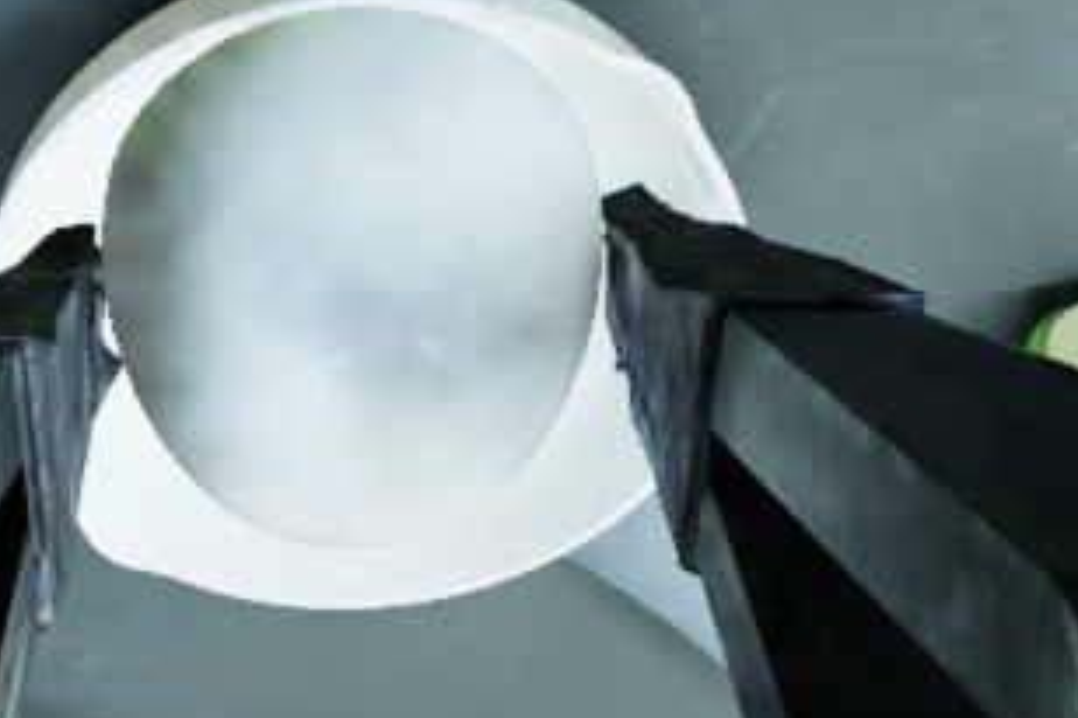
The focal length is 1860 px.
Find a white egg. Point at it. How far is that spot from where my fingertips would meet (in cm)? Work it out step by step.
Where the fingertips would meet: pixel (351, 255), depth ≈ 15.4 cm
White egg: pixel (313, 359), depth ≈ 12.4 cm
Ahead = object depth − fingertip depth = 12.4 − 15.4 = -3.0 cm
Right of the fingertips ≈ -0.3 cm
Down from the fingertips ≈ 0.7 cm
Total distance = √(ahead² + right² + down²) = √((-3.0)² + (-0.3)² + 0.7²) = 3.1 cm
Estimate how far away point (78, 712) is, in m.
0.377
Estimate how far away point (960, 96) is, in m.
0.294
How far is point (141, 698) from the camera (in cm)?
37.5
